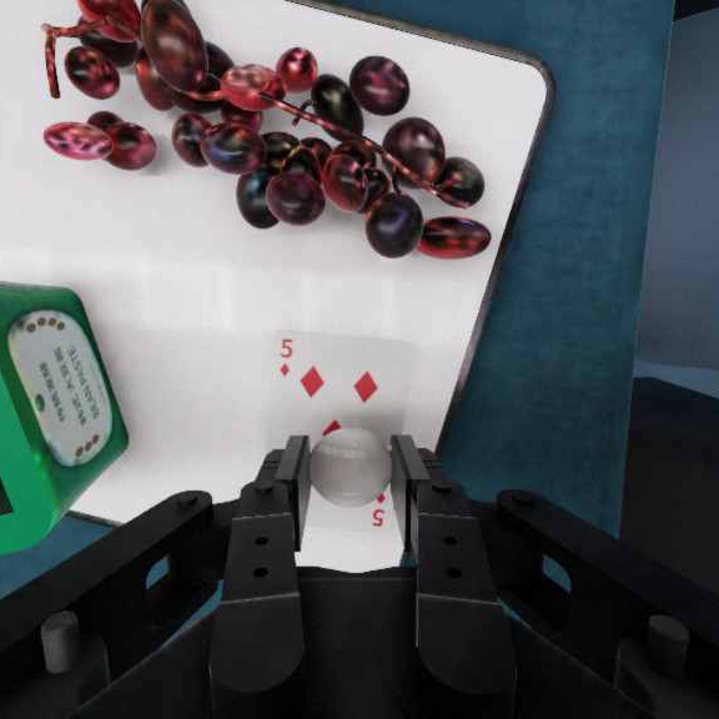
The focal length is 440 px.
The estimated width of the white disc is 2.8 centimeters.
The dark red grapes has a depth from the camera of 12.9 centimeters.
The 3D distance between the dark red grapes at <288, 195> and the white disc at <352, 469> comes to 9.1 centimeters.
